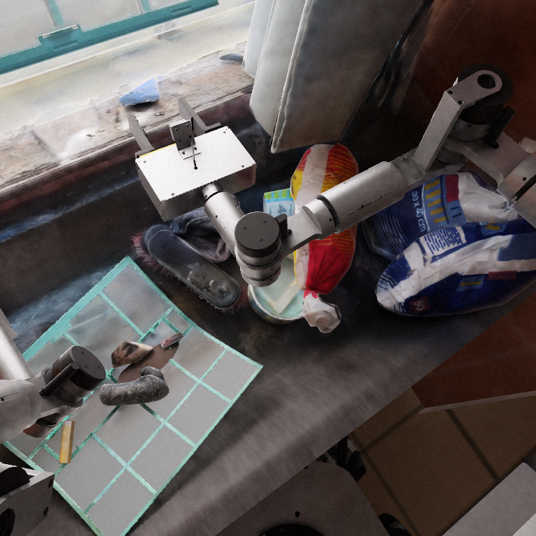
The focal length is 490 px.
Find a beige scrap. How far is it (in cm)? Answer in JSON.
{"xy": [124, 356], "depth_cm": 80.4}
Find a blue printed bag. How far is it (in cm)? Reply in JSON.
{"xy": [497, 269], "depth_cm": 80.0}
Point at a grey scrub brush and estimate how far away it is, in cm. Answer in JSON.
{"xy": [163, 242], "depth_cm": 85.0}
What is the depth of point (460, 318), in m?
0.86
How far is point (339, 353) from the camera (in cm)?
86.5
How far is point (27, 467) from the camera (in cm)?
74.3
